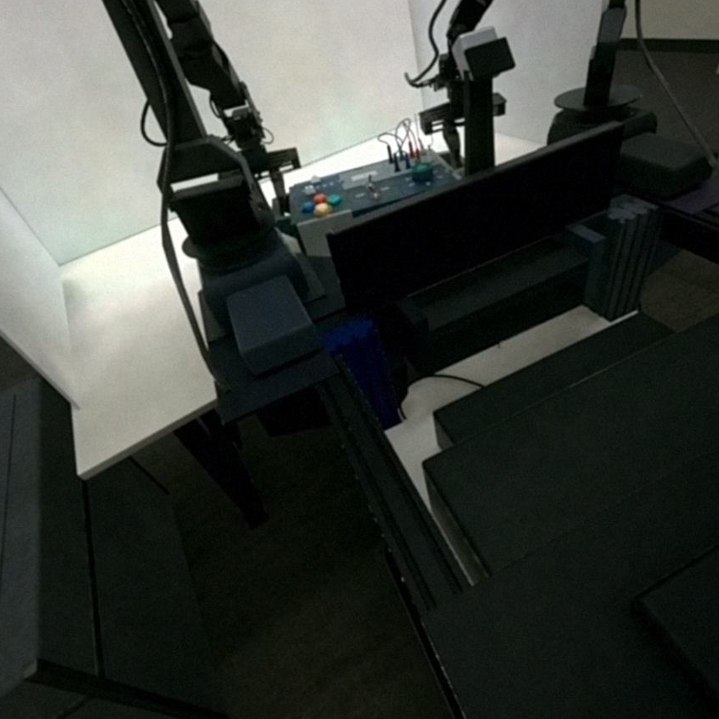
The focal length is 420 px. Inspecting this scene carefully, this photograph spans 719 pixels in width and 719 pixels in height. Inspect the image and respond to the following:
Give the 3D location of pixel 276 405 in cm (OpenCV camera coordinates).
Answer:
(-9.8, 5.4, 51.0)

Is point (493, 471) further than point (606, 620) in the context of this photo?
Yes

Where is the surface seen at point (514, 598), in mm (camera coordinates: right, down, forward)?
(98, 150, 265)

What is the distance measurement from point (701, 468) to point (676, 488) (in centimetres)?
2.6

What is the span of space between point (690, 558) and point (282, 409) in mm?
402

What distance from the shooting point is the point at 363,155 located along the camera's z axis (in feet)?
4.000

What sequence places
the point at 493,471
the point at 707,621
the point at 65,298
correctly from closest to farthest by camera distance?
the point at 707,621, the point at 493,471, the point at 65,298

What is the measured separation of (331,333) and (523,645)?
1.169ft

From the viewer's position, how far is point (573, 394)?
0.438m

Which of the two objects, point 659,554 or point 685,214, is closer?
point 659,554

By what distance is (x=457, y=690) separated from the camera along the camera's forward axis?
0.788 ft

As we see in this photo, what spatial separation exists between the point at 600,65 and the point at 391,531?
66.9 centimetres

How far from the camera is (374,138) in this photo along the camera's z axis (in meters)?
1.306

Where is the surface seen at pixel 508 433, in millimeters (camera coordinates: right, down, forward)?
(151, 74, 423)

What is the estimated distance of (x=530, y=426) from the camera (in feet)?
1.387

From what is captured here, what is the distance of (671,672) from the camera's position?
0.734 ft

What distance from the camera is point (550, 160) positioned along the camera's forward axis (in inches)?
19.46

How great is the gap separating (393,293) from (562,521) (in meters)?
0.310

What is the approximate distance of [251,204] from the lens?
0.517 m

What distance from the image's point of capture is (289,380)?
45.9cm

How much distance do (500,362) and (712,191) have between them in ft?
1.172

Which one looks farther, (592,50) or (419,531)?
(592,50)

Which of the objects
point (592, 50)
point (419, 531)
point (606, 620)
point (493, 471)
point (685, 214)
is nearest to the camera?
point (606, 620)
